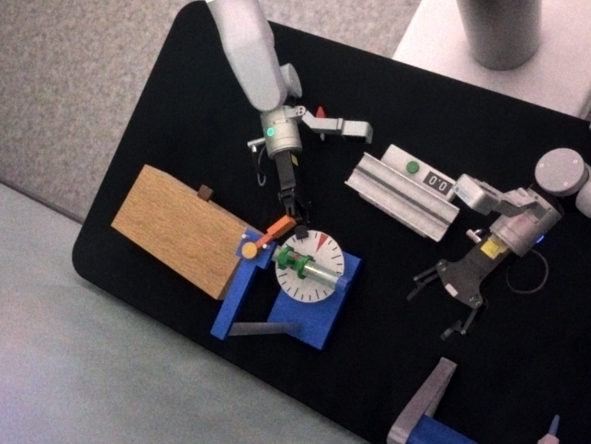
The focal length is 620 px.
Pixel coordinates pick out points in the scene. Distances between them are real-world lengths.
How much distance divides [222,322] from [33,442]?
26.8 cm

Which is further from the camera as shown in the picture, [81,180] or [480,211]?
[81,180]

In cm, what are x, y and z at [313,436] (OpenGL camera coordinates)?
(2.7, -32.2, -93.5)

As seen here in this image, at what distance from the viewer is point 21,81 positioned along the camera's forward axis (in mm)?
2354

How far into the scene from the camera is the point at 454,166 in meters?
1.014

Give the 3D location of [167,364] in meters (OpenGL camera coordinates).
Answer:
(-0.200, -0.222, -0.974)

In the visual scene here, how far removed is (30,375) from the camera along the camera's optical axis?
27.87 inches

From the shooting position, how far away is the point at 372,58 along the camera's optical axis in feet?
3.580

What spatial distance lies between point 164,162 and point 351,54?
41.0 cm

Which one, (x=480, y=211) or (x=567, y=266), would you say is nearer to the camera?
(x=480, y=211)

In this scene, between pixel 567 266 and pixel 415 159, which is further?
pixel 415 159

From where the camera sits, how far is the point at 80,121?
7.314 feet

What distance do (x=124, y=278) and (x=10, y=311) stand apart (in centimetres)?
31.3

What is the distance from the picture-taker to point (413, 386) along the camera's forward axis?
3.230ft

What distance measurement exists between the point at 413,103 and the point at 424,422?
0.535m

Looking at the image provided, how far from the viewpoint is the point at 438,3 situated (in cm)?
157.6

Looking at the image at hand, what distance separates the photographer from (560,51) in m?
1.457

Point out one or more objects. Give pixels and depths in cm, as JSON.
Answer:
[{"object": "clear tube", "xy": [329, 281], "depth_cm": 88.9}, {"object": "balance", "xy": [407, 191], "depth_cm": 99.6}, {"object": "case", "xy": [156, 200], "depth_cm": 110.8}, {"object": "stand", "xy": [308, 317], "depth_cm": 103.8}]
